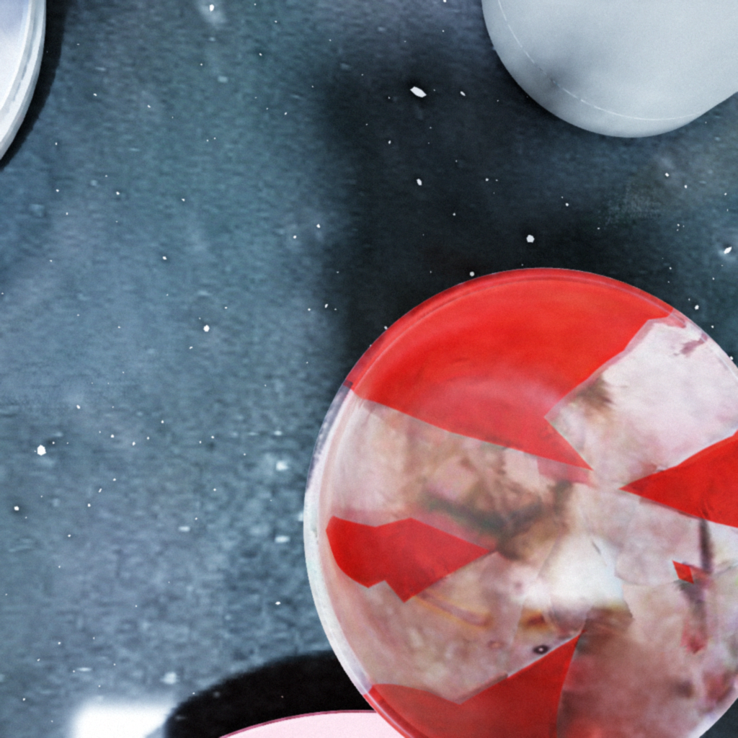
Who's closer to the camera, point [494, 178] or point [620, 650]? -> Point [620, 650] is closer to the camera.
Could you estimate how far point [129, 530] is from the camera? -> About 9 inches.
Estimate the camera's range to point [285, 57]. -> Approximately 10 inches.
Estimate the distance that separates point [620, 650] and point [581, 513]. -> Around 2 inches.
Estimate the true distance between point [625, 407] and point [285, 57]. -> Roughly 7 inches in a straight line.
